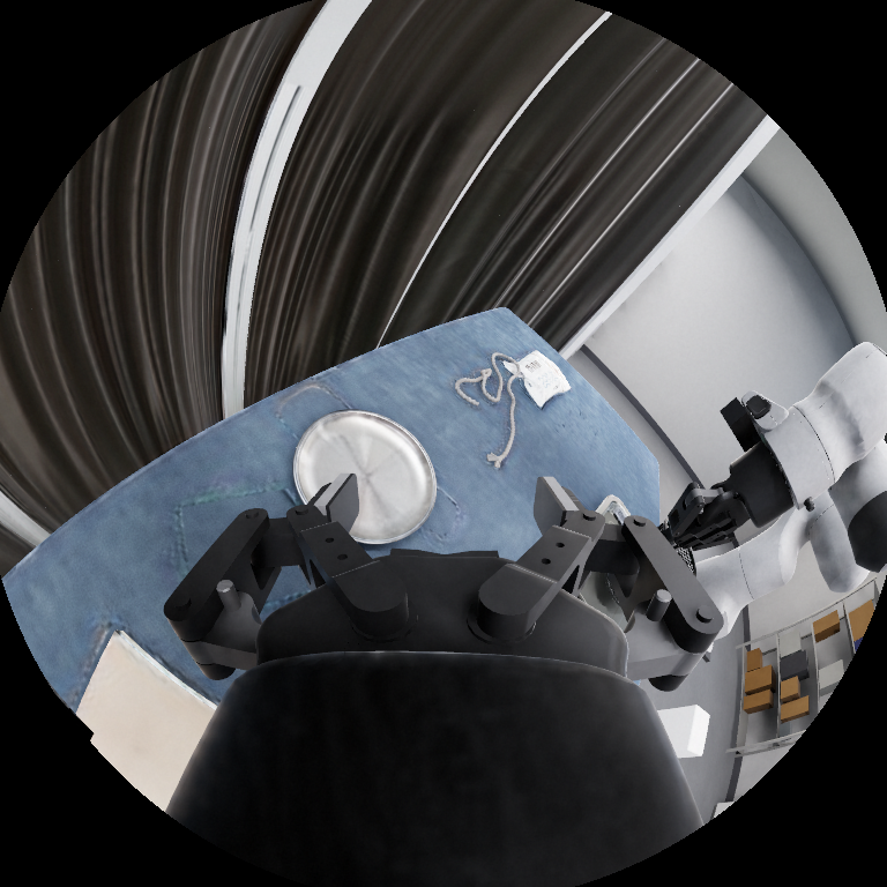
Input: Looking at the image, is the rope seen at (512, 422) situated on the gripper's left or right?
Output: right
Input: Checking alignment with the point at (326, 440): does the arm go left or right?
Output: left
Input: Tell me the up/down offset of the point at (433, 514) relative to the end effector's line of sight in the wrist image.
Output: 87mm down
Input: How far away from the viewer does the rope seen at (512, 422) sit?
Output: 452mm
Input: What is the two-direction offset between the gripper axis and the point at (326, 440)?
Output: 116mm left and 13mm down
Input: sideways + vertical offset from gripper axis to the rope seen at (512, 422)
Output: 91mm right and 32mm down
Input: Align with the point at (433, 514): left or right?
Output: left
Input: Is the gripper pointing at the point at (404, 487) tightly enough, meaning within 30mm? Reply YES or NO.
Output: NO
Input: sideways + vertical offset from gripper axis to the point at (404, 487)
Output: 42mm left and 62mm down
